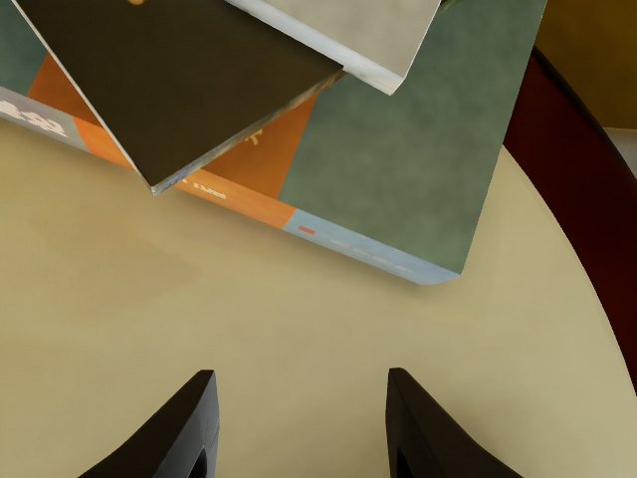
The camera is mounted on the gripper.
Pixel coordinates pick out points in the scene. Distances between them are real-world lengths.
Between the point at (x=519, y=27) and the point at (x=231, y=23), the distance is 12.0 cm.
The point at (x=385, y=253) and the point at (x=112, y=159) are 10.0 cm apart.
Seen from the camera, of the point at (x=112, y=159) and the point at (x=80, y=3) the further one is the point at (x=112, y=159).
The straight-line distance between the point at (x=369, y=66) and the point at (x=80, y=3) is 6.4 cm.
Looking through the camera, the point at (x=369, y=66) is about 13.0 cm away.
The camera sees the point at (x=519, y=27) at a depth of 20.5 cm.
